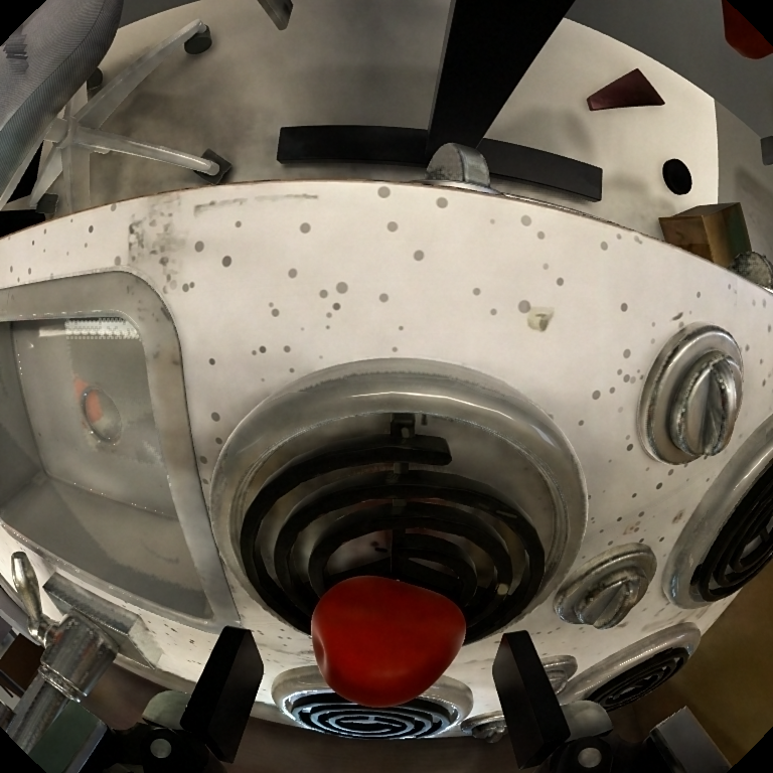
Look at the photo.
Looking at this frame, how far are the fingertips from the stove knob at [717, 415]?
Answer:
12.6 centimetres
how should u move the fingers to reach the point at [123, 385] (side, height, depth)
Answer:
left 15.7 centimetres; up 5.2 centimetres; forward 10.1 centimetres
what is distance of the tap lever at [24, 560] to the camera
Answer:
12.7 centimetres
Where is the tap lever at [24, 560] vertically relative to where my hand is pointing, in the wrist camera image?
Answer:
down 5.3 centimetres
Lateral shift needed to align the end effector with the hob knob at [615, 596]?
Answer:
right 10.1 centimetres
I need the approach-axis distance from the fingertips to the hob knob at [615, 596].
Answer:
2.1 centimetres
If we only count the gripper's forward direction, how far is the point at [225, 586] from the fingertips?
Answer:
4.0 centimetres
